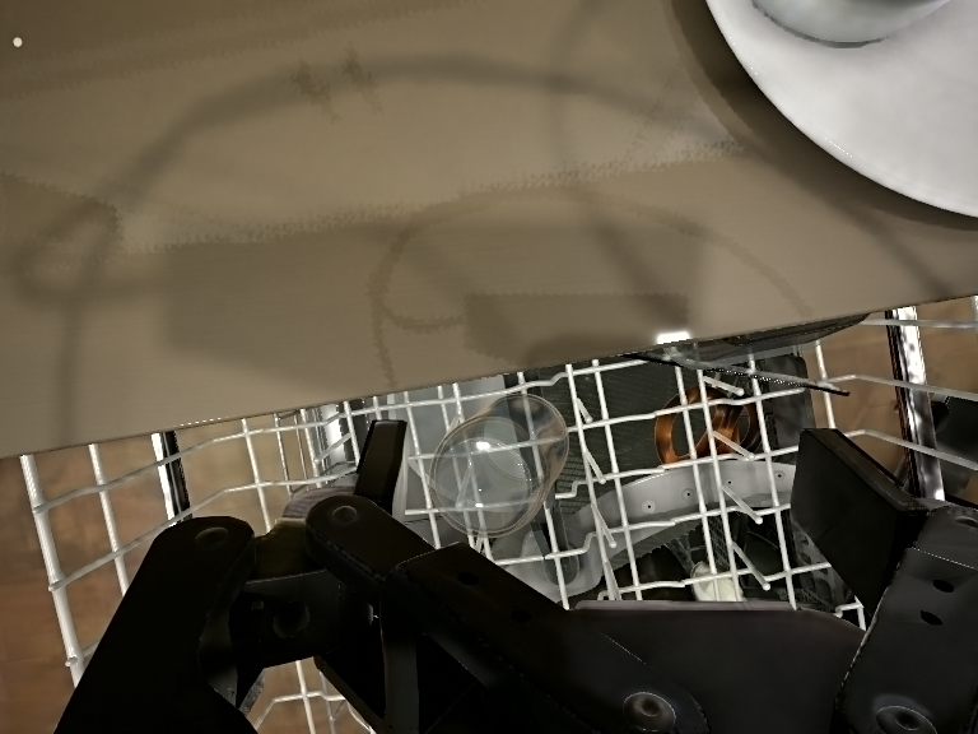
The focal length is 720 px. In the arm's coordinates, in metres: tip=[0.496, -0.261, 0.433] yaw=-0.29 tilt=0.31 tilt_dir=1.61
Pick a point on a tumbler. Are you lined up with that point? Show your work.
Tumbler: pixel (517, 474)
Going straight down, the gripper lands at: (546, 358)
Gap right in the image ≈ -0.020 m
Gap up in the image ≈ -0.051 m
Image right, in the arm's axes = (cos(yaw), sin(yaw)) = (cos(-0.29), sin(-0.29)) = (0.958, -0.286)
Image up, in the arm's axes = (-sin(yaw), cos(yaw)) = (0.286, 0.958)
Move = gap right * image right + gap up * image up = -0.020 * (0.958, -0.286) + (-0.051) * (0.286, 0.958) = (-0.034, -0.043) m
Goal = tip + move = (0.496, -0.261) + (-0.034, -0.043) = (0.462, -0.304) m
Distance to move = sqrt((-0.034)^2 + (-0.043)^2) = 0.055 m
Lined up (within 0.02 m)? 0.055 >= 0.02, so no
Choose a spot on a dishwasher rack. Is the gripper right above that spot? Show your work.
Dishwasher rack: pixel (624, 516)
Going straight down, the gripper lands at: (546, 358)
Gap right in the image ≈ 0.059 m
Gap up in the image ≈ -0.113 m
Image right, in the arm's axes = (cos(yaw), sin(yaw)) = (cos(-0.29), sin(-0.29)) = (0.958, -0.286)
Image up, in the arm's axes = (-sin(yaw), cos(yaw)) = (0.286, 0.958)
Move = gap right * image right + gap up * image up = 0.059 * (0.958, -0.286) + (-0.113) * (0.286, 0.958) = (0.024, -0.125) m
Goal = tip + move = (0.496, -0.261) + (0.024, -0.125) = (0.520, -0.386) m
Distance to move = sqrt(0.024^2 + (-0.125)^2) = 0.127 m
Lined up (within 0.02 m)? 0.127 >= 0.02, so no
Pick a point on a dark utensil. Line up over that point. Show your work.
Dark utensil: pixel (832, 388)
Going straight down, the gripper lands at: (546, 358)
Gap right in the image ≈ 0.195 m
Gap up in the image ≈ -0.011 m
Image right, in the arm's axes = (cos(yaw), sin(yaw)) = (cos(-0.29), sin(-0.29)) = (0.958, -0.286)
Image up, in the arm's axes = (-sin(yaw), cos(yaw)) = (0.286, 0.958)
Move = gap right * image right + gap up * image up = 0.195 * (0.958, -0.286) + (-0.011) * (0.286, 0.958) = (0.184, -0.066) m
Goal = tip + move = (0.496, -0.261) + (0.184, -0.066) = (0.680, -0.327) m
Distance to move = sqrt(0.184^2 + (-0.066)^2) = 0.195 m
Lined up before the move (within 0.02 m)? 0.195 >= 0.02, so no
